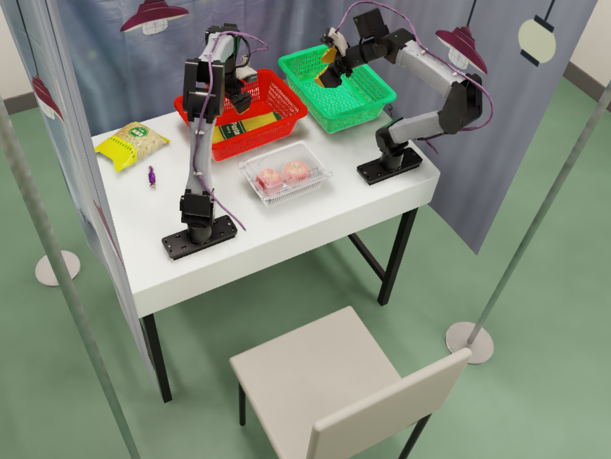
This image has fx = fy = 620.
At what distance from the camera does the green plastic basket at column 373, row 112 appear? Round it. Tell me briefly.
The camera is 2.0 meters from the green plastic basket at column 373, row 112.

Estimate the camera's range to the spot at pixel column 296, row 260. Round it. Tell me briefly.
Close to 2.6 meters.

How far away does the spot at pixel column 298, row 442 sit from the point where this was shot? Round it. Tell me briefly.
I'd say 1.6 meters.

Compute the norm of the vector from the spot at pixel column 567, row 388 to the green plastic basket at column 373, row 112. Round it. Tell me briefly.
Approximately 1.2 meters.

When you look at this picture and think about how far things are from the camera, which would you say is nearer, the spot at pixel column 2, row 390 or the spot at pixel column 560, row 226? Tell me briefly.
The spot at pixel column 2, row 390, it seems.

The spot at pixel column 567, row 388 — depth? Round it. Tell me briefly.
That's 2.3 meters.

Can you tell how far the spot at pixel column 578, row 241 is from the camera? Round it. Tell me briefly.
Depth: 2.7 meters.

